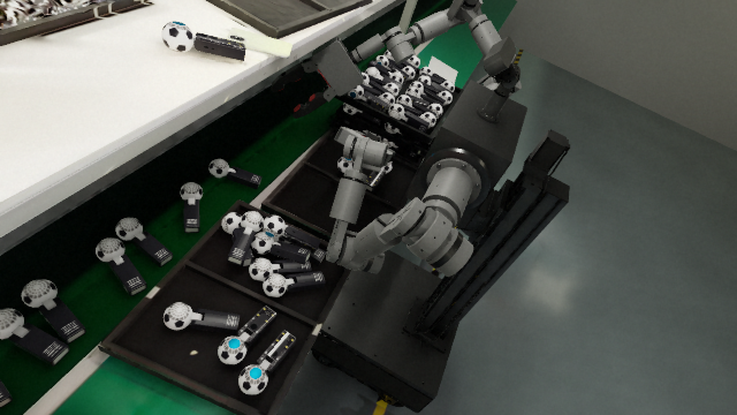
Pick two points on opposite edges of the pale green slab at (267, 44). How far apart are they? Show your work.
Real size ≈ 15.9 cm
Edge pixels: (228, 34), (291, 51)
Size in pixels = √((291 - 228)² + (51 - 34)²) = 65 px
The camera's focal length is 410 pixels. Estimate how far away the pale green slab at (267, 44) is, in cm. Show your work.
Distance from the camera = focal length × real size / size in pixels = 410 × 15.9 / 65 = 100.3 cm
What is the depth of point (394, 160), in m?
1.71
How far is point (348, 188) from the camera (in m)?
1.04
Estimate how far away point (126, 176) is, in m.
1.30
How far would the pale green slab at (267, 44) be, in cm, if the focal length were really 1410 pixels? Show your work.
Distance from the camera = focal length × real size / size in pixels = 1410 × 15.9 / 65 = 344.9 cm
